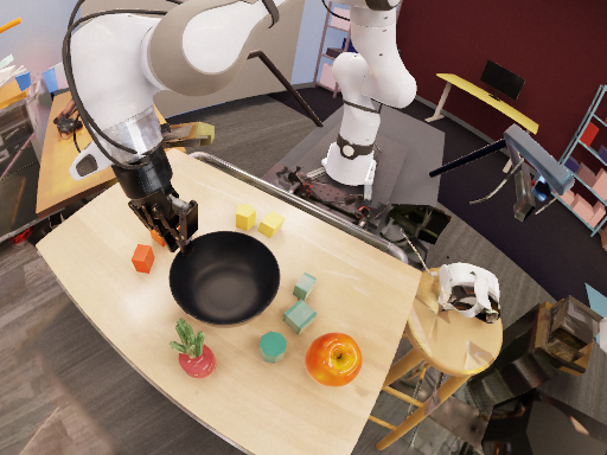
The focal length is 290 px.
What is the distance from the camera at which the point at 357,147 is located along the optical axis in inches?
32.45

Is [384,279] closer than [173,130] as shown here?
No

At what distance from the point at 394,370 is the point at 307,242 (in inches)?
17.44

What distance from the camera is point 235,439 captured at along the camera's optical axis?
313mm

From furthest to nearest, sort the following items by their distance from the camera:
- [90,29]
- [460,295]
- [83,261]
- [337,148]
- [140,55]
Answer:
[337,148], [460,295], [83,261], [140,55], [90,29]

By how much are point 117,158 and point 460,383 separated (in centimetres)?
84.6

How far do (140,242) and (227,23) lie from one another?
0.438 metres

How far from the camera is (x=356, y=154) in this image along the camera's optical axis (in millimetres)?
841

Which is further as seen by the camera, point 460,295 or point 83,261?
point 460,295

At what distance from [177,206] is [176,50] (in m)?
0.199

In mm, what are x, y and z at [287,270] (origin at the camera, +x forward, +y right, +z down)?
(525, -29, 79)

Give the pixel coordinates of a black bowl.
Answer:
(200, 283)

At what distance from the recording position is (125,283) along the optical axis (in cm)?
44.0

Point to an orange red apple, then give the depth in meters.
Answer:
(336,366), 0.337 meters

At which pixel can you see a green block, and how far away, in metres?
(304, 282), 0.475 metres

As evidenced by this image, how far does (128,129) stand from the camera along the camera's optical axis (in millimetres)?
271

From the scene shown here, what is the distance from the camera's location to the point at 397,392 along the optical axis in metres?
0.757

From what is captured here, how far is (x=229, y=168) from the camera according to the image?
0.743 m

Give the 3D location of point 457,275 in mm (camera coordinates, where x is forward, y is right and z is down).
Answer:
(587, 345, 108)

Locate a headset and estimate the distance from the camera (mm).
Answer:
[466,281], 576 mm

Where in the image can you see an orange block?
(144,254)

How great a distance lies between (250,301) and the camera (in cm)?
46.4
